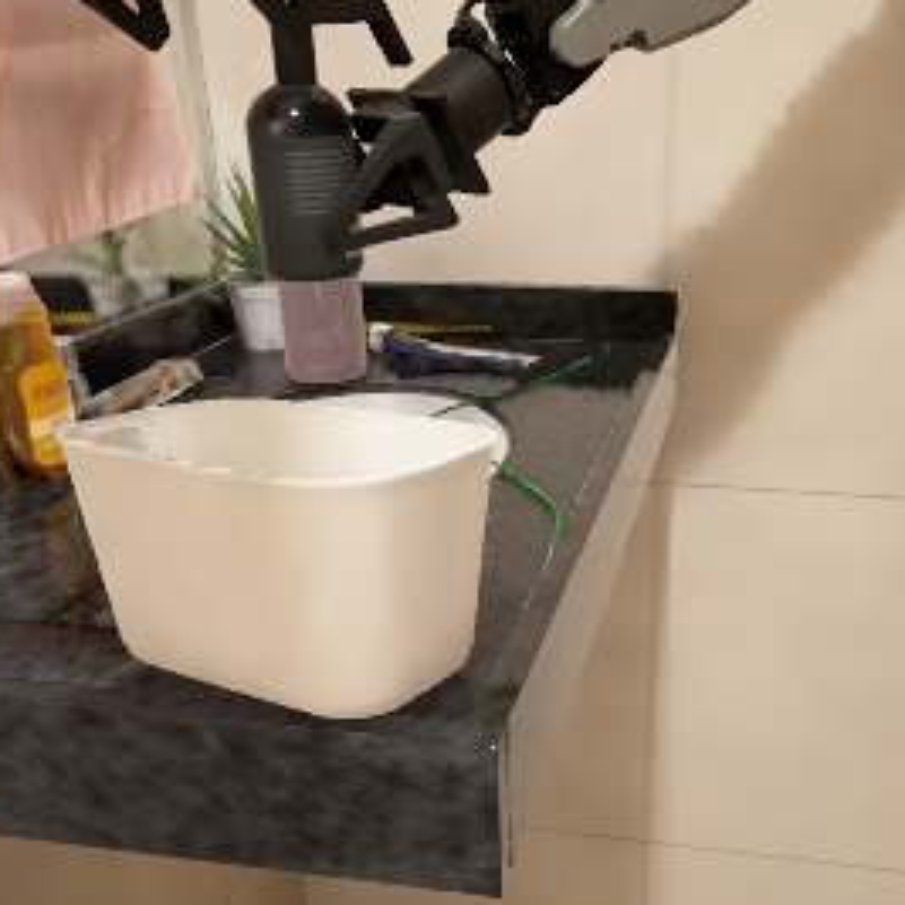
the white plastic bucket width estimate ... 17.2 cm
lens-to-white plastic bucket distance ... 44.4 cm
